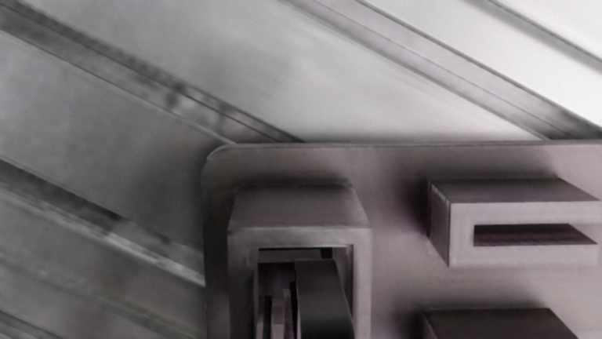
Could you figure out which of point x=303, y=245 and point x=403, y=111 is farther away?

Point x=403, y=111.

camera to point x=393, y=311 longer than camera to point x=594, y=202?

Yes.

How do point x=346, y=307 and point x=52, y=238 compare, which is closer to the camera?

Point x=346, y=307.

